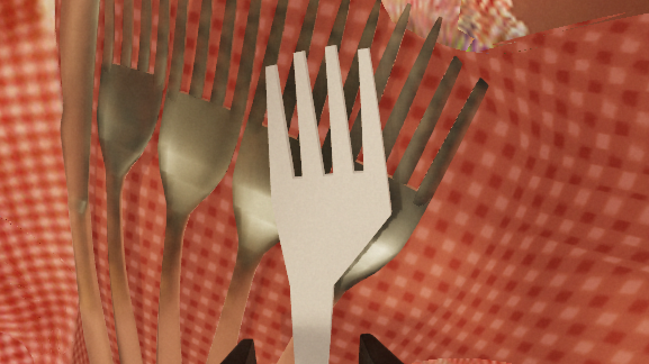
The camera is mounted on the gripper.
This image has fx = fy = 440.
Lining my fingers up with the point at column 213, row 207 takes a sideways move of 2.6 centimetres left.
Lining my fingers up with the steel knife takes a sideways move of 7.4 centimetres left.
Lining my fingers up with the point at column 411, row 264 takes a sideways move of 2.7 centimetres right.
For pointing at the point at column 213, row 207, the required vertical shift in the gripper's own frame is up.
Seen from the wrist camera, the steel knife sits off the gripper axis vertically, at 4.6 centimetres up.
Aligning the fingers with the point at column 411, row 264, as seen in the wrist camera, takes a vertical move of 2.5 centimetres up.
